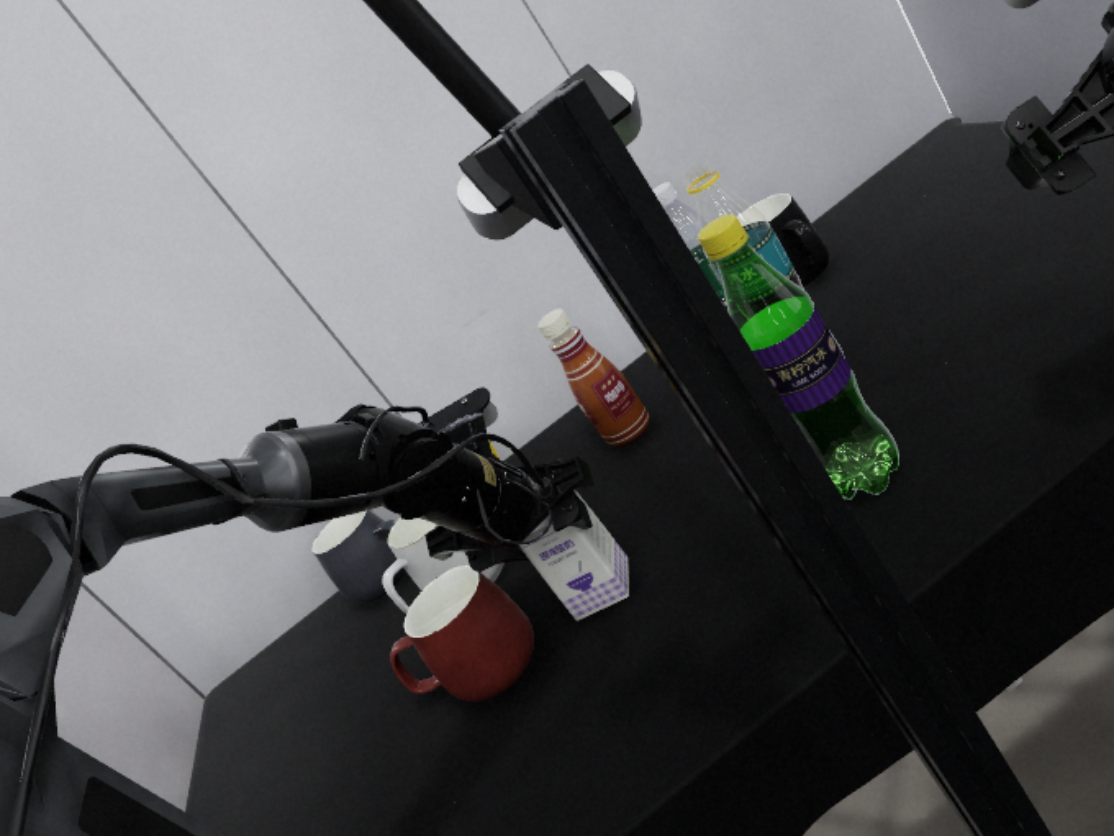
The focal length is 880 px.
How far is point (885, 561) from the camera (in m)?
0.617
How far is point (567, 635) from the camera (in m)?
0.761
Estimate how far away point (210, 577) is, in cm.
106.7
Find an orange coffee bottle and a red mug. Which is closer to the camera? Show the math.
Orange coffee bottle: at (603, 404), depth ≈ 93.9 cm
Red mug: at (462, 612), depth ≈ 71.7 cm
Comparison: 71.7 < 93.9
Closer: red mug
